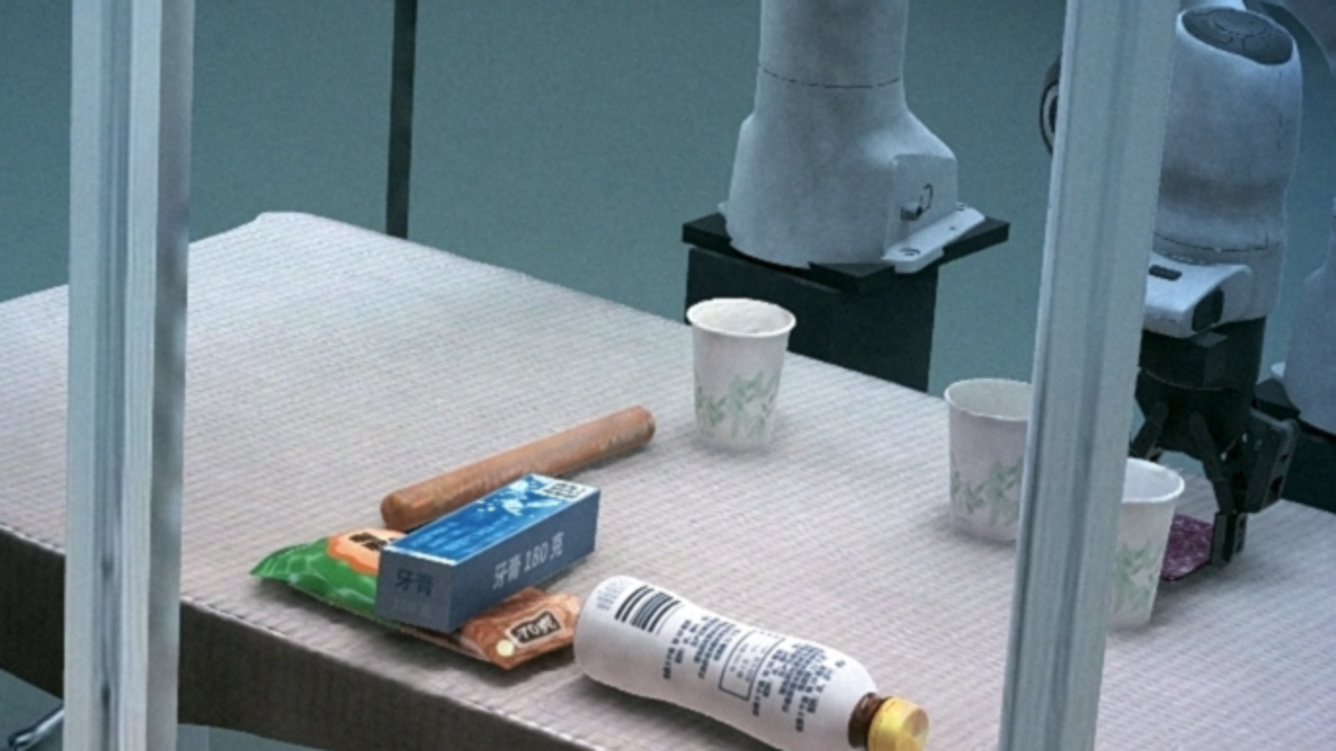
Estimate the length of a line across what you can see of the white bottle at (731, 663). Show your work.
Actual size ≈ 5.5 cm
Edge pixels: (712, 717), (746, 624)
Apparent size = √((746 − 712)² + (717 − 624)²) = 99 px
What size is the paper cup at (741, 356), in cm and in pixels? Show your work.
Actual size ≈ 10.6 cm
Edge pixels: (741, 298), (741, 452)
Apparent size = 452 − 298 = 154 px
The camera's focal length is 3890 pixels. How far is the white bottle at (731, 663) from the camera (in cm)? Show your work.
Distance = focal length × actual size / apparent size = 3890 × 5.5 / 99 = 216.1 cm
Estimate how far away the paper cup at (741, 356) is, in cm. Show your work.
Distance = focal length × actual size / apparent size = 3890 × 10.6 / 154 = 267.8 cm
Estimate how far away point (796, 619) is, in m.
2.355
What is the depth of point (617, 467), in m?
2.574
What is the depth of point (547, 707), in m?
2.218
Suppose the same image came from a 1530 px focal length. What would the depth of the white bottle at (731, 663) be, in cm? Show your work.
Distance = focal length × actual size / apparent size = 1530 × 5.5 / 99 = 85.0 cm
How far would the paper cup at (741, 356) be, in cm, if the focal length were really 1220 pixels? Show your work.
Distance = focal length × actual size / apparent size = 1220 × 10.6 / 154 = 84.0 cm
